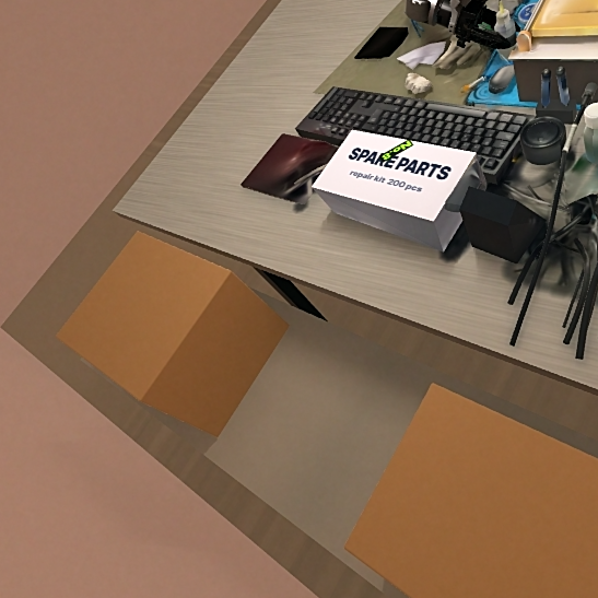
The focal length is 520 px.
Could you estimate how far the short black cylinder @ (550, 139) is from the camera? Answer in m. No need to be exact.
0.74 m
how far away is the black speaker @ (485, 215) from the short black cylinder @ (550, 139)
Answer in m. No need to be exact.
0.20 m
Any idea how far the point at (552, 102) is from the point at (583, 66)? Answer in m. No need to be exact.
0.07 m
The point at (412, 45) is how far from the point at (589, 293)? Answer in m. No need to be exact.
0.70 m
